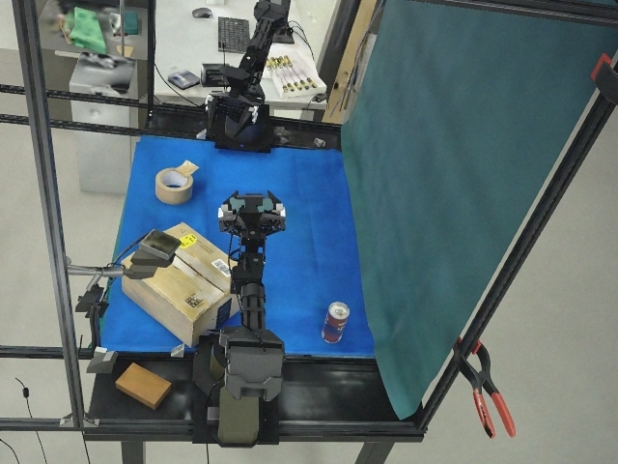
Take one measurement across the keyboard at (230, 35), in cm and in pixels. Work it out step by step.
Real span ≈ 13.7 cm
Edge pixels: (218, 35), (250, 35)
Apparent span = 250 − 218 = 32 px
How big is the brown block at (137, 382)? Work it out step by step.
Real span ≈ 10.8 cm
Edge pixels: (122, 373), (164, 397)
Apparent span = √((164 − 122)² + (397 − 373)²) = 48 px
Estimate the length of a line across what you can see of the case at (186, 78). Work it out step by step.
Real span ≈ 9.5 cm
Edge pixels: (172, 84), (195, 75)
Apparent span = √((195 − 172)² + (84 − 75)²) = 25 px
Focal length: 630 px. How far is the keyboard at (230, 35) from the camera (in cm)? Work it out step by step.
Depth = focal length × real span / apparent span = 630 × 13.7 / 32 = 269.7 cm
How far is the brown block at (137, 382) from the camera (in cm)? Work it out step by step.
Depth = focal length × real span / apparent span = 630 × 10.8 / 48 = 141.8 cm
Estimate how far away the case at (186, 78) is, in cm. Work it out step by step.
Depth = focal length × real span / apparent span = 630 × 9.5 / 25 = 239.4 cm
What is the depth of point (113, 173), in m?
2.830
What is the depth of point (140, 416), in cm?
138.2
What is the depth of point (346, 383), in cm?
153.3
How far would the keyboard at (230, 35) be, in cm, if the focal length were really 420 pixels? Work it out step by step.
Depth = focal length × real span / apparent span = 420 × 13.7 / 32 = 179.8 cm
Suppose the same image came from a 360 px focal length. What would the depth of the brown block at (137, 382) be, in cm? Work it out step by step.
Depth = focal length × real span / apparent span = 360 × 10.8 / 48 = 81.0 cm
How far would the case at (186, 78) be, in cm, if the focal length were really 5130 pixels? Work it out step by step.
Depth = focal length × real span / apparent span = 5130 × 9.5 / 25 = 1949.4 cm
